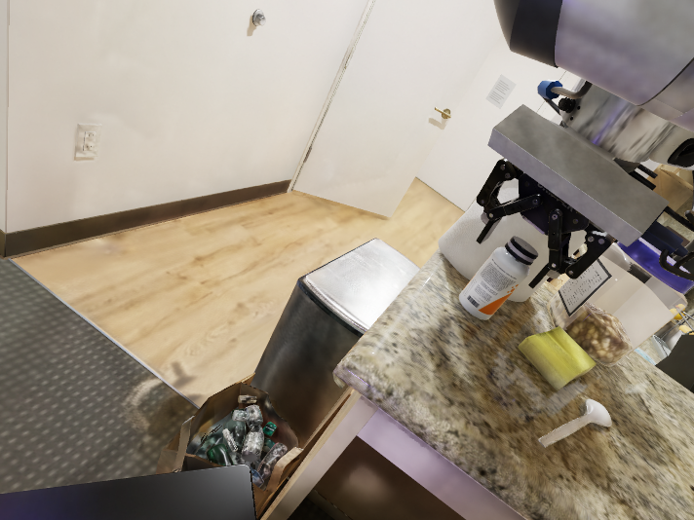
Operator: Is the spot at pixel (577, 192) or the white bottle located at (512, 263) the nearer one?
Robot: The spot at pixel (577, 192)
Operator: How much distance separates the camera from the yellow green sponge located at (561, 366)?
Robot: Approx. 42.4 cm
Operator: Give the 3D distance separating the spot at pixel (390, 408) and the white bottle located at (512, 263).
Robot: Approx. 22.9 cm
